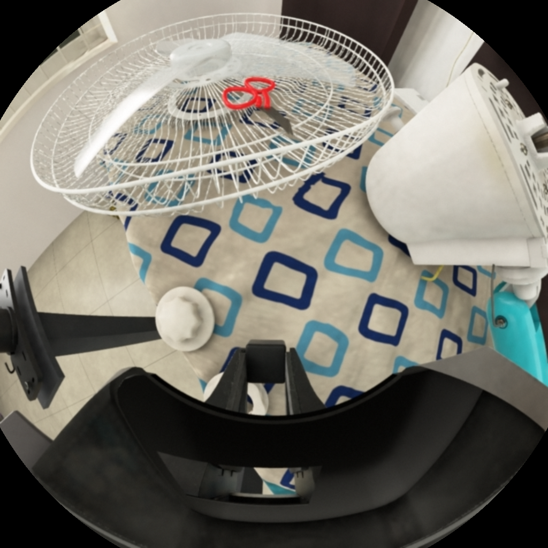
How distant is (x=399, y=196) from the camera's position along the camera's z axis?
0.443ft

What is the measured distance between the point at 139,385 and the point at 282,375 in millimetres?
101

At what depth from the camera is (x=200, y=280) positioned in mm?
188

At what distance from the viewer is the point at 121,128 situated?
21.3 centimetres

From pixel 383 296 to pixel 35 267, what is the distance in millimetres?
2012

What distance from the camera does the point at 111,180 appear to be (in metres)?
0.208

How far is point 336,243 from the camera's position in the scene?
191 millimetres

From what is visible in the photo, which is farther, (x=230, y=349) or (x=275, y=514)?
(x=230, y=349)

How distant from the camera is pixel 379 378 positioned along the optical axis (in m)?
0.173

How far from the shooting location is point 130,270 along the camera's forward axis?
0.943 meters

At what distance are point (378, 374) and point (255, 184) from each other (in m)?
0.224

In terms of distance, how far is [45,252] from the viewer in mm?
926

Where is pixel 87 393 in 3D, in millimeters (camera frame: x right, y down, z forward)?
(-1100, 705, 797)

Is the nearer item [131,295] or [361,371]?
[361,371]

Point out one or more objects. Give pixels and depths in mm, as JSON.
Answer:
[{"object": "small black box", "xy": [259, 358], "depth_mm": 104}, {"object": "white blade cap", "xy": [175, 316], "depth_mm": 159}, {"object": "red handled scissors", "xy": [268, 111], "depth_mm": 155}, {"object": "translucent white fan blade", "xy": [271, 55], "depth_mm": 169}, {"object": "fan stand", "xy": [431, 183], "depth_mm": 99}]

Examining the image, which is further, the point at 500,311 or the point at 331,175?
the point at 331,175

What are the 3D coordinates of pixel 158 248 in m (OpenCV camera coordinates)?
(-0.115, -0.026, 0.192)

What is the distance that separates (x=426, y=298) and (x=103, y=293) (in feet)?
4.285
